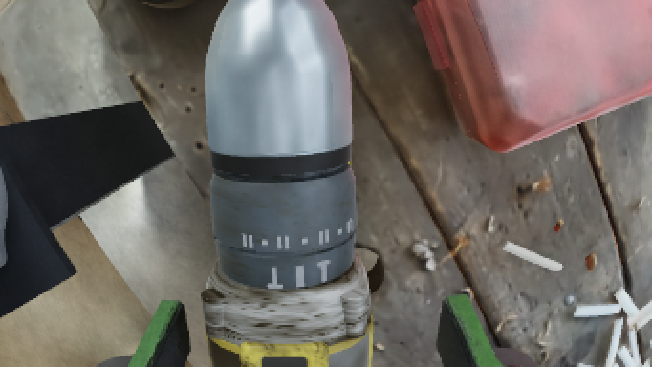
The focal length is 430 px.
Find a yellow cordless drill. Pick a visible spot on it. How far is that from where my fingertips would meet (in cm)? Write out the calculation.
Where the fingertips would meet: at (313, 305), depth ≈ 14.9 cm
Yellow cordless drill: at (299, 234), depth ≈ 10.8 cm
Forward = object depth - fingertip depth = 10.8 - 14.9 = -4.1 cm
Right of the fingertips ≈ -0.6 cm
Down from the fingertips ≈ -3.7 cm
Straight-line distance = √(forward² + right² + down²) = √((-4.1)² + (-0.6)² + (-3.7)²) = 5.6 cm
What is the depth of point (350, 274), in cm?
11.9
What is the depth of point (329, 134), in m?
0.11
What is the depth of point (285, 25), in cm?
10.4
